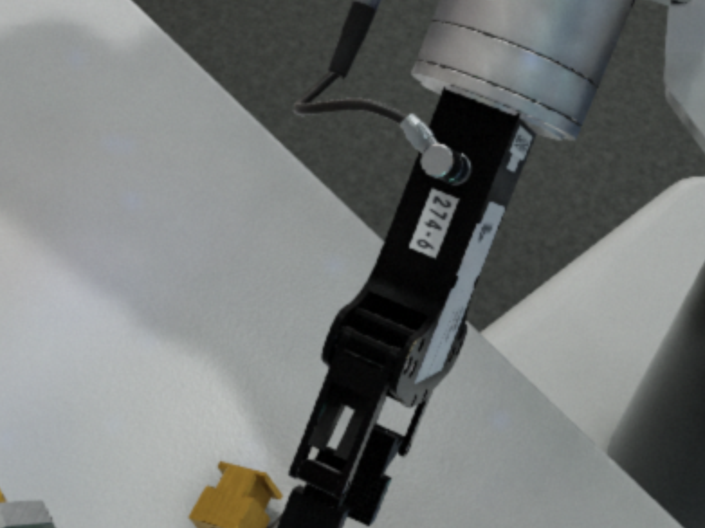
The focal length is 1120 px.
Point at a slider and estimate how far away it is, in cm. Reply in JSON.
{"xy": [231, 516], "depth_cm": 44.3}
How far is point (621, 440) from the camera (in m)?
0.96
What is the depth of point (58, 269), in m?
0.53
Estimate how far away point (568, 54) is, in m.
0.33
